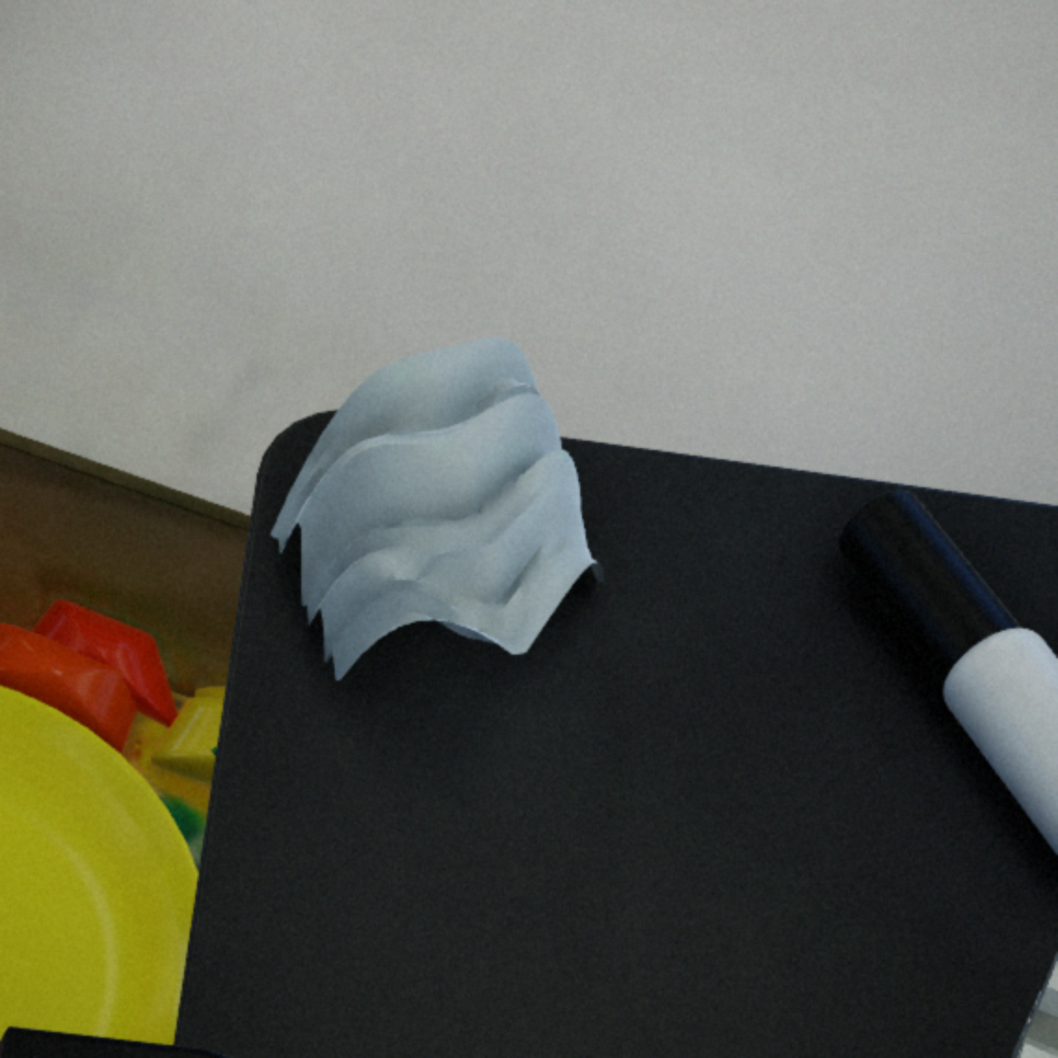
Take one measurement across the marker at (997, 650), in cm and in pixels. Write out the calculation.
True size ≈ 1.6 cm
Edges: (944, 691), (1027, 629)
Size in the image = √((1027 - 944)² + (691 - 629)²) = 104 px
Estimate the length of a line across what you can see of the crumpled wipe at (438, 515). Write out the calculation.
True size ≈ 4.5 cm
Edges: (301, 572), (572, 460)
Size in the image = √((572 - 301)² + (572 - 460)²) = 293 px
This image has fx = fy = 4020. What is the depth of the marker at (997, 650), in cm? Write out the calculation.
Depth = focal length × true size / size in the image = 4020 × 1.6 / 104 = 61.8 cm
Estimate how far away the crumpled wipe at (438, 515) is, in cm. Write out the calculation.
Depth = focal length × true size / size in the image = 4020 × 4.5 / 293 = 61.7 cm
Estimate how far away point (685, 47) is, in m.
1.708
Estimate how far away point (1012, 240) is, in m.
1.665
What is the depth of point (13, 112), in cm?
163.5
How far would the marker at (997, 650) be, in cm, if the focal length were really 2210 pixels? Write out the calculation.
Depth = focal length × true size / size in the image = 2210 × 1.6 / 104 = 34.0 cm
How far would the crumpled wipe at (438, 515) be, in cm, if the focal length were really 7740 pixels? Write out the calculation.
Depth = focal length × true size / size in the image = 7740 × 4.5 / 293 = 118.9 cm
